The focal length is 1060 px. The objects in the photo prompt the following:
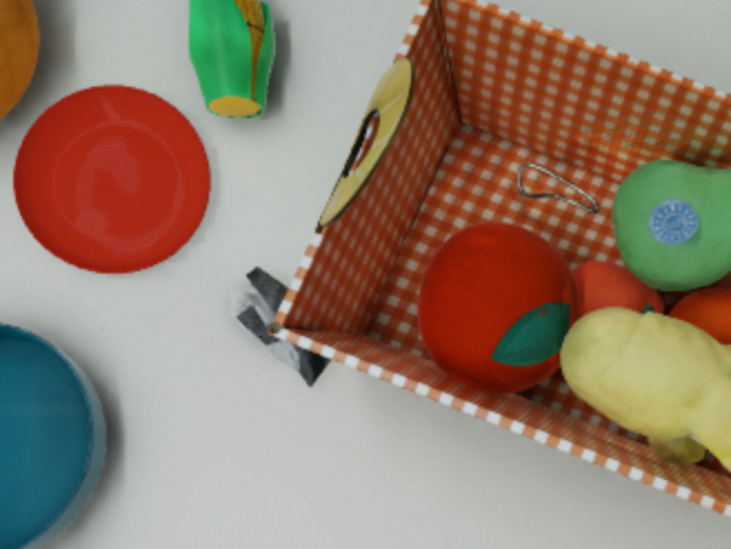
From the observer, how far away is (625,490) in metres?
0.519

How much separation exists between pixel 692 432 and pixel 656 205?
106 mm

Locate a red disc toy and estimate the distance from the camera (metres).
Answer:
(116, 181), 0.580 metres

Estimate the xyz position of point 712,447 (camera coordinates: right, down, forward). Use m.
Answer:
(0.151, 0.076, 0.442)

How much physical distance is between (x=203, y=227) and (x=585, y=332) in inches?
8.61

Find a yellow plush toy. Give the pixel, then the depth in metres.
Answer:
(638,356), 0.444 metres

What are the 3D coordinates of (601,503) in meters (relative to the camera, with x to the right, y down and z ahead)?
(0.118, 0.116, 0.519)

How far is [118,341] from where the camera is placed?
0.563 metres

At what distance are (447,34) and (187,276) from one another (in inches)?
7.20

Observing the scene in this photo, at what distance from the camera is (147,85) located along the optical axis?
598 millimetres

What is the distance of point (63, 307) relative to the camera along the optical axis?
1.871 ft

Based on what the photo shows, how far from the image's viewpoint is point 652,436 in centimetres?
46.0

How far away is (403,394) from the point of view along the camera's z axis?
21.36 inches

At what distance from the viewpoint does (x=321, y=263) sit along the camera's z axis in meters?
0.469

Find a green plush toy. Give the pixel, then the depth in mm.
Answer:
(652,218), 478 mm

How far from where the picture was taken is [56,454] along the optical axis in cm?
54.8
